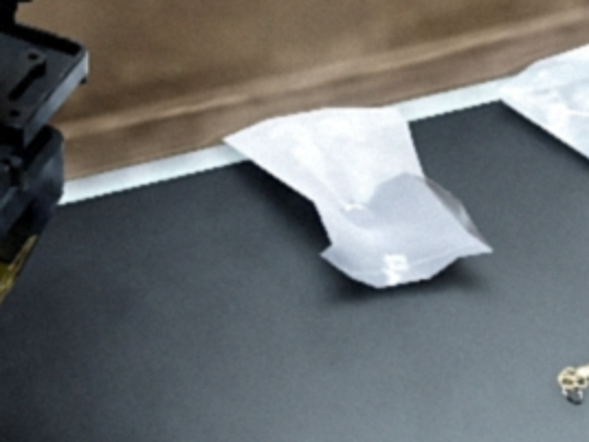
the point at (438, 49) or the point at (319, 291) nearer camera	the point at (319, 291)
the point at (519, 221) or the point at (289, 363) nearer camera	the point at (289, 363)
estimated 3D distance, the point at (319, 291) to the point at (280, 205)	4.5 cm
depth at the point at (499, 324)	47.1 cm
